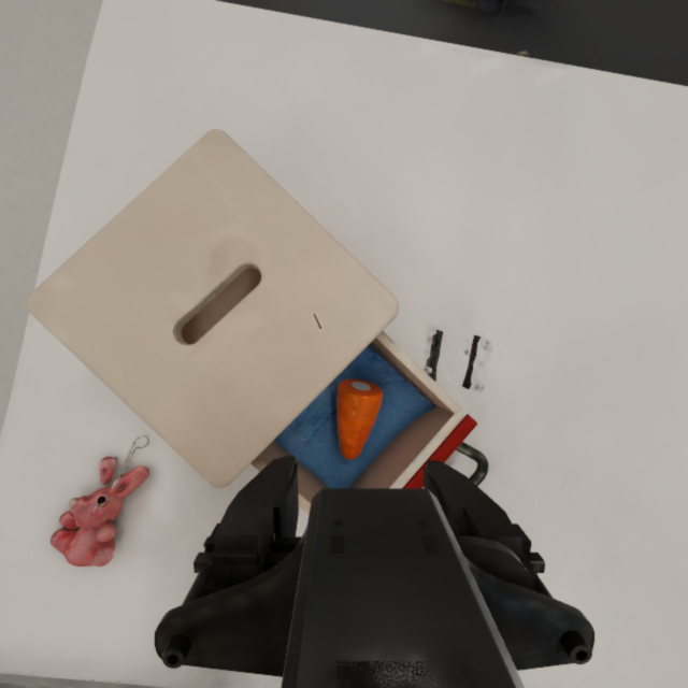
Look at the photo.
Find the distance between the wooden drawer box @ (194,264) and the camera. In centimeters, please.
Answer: 18.7cm, roughly.
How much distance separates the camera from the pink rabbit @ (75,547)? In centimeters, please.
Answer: Around 25.5cm.
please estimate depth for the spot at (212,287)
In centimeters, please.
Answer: About 18.7cm.
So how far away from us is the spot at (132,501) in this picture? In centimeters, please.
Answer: About 28.3cm from the camera.
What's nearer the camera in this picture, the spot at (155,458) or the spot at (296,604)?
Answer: The spot at (296,604) is nearer.
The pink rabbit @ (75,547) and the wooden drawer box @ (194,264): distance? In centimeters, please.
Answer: About 24.8cm, straight-line.
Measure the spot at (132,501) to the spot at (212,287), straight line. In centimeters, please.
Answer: Around 22.3cm, point to point.
